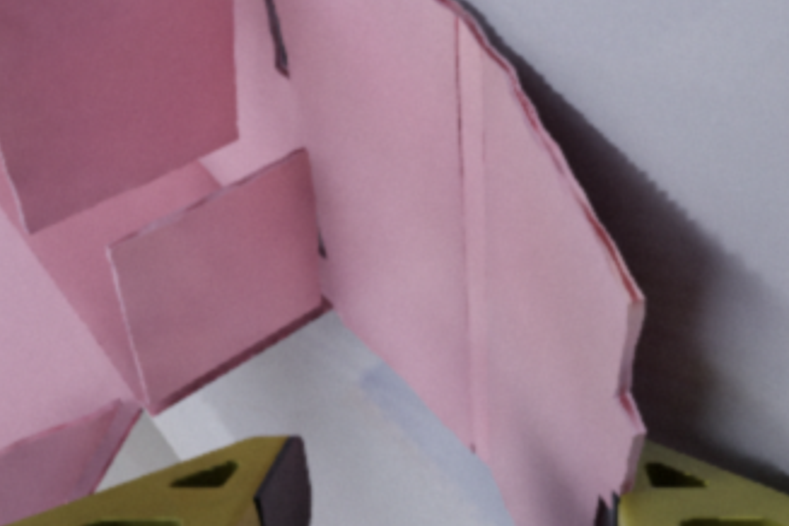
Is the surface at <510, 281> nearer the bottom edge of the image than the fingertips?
No.
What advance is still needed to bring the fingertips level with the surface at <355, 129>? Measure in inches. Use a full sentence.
The surface at <355, 129> lies ahead of the gripper tips, along the gripper axis, by 1.5 inches.
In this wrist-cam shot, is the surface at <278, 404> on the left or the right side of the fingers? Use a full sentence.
Compared with the jaws, the surface at <278, 404> is off to the left.
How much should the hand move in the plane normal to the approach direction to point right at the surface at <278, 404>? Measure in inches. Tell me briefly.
The gripper should go 2.7 inches left and 4.9 inches down.
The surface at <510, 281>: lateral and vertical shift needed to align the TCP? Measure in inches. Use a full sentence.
In the plane perpendicular to the gripper's axis, the tool must move to align with the surface at <510, 281> by 0.3 inches right and 0.7 inches up.
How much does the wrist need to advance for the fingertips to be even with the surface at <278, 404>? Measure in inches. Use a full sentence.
The approach depth from the fingertips to the surface at <278, 404> is about 5.6 inches.
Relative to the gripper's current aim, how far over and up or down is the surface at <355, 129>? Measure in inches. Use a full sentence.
For the TCP to aim directly at the surface at <355, 129>, the required in-plane correction is 0.6 inches left and 1.0 inches up.
